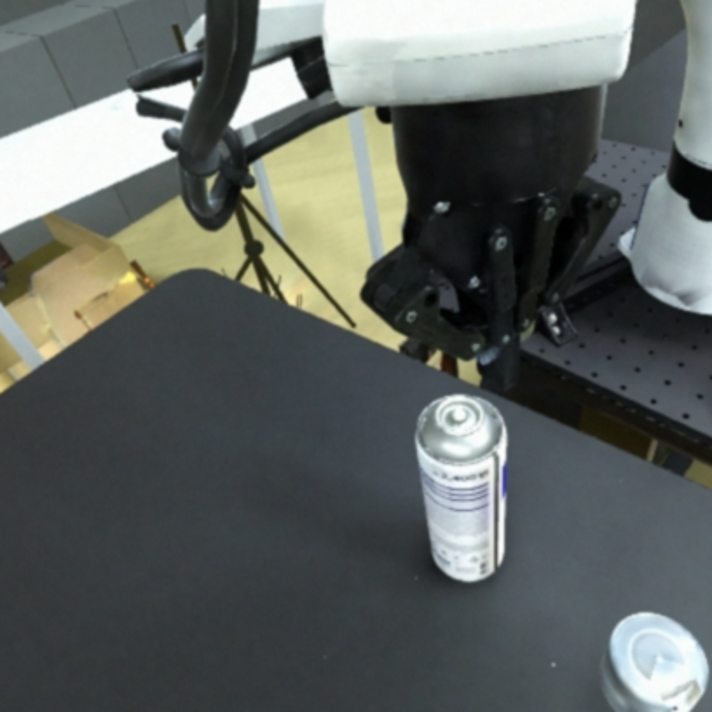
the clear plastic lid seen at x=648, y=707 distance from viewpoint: 36.4 centimetres
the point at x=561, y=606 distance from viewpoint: 45.6 centimetres
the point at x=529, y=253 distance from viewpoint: 24.3 centimetres
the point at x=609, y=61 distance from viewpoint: 11.6 centimetres
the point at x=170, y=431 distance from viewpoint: 65.7 centimetres
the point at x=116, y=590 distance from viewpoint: 53.0 centimetres
